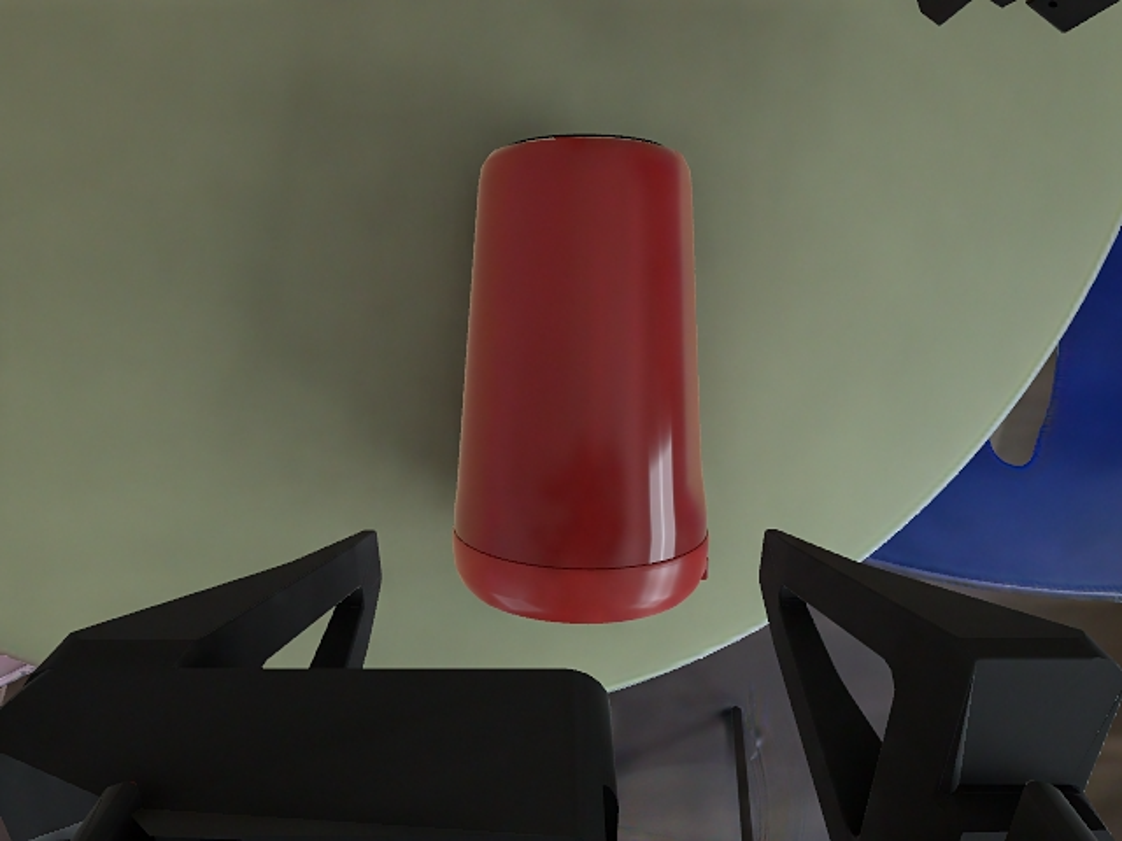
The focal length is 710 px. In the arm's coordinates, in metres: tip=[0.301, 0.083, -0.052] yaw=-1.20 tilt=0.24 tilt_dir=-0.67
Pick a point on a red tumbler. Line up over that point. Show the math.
Red tumbler: pixel (600, 368)
Spot straight below the gripper: (538, 488)
Offset right in the picture: about 0.018 m
Offset up in the picture: about 0.035 m
Picture right, in the arm's axes = (cos(yaw), sin(yaw)) = (cos(-1.20), sin(-1.20)) = (0.362, -0.932)
Picture up, in the arm's axes = (-sin(yaw), cos(yaw)) = (0.932, 0.362)
Move = offset right * picture right + offset up * picture up = 0.018 * (0.362, -0.932) + 0.035 * (0.932, 0.362) = (0.039, -0.004) m
New position = tip + move = (0.301, 0.083) + (0.039, -0.004) = (0.340, 0.079) m
Distance to move = sqrt(0.039^2 + (-0.004)^2) = 0.039 m
Already lined up (within 0.02 m)? 0.039 >= 0.02, so no
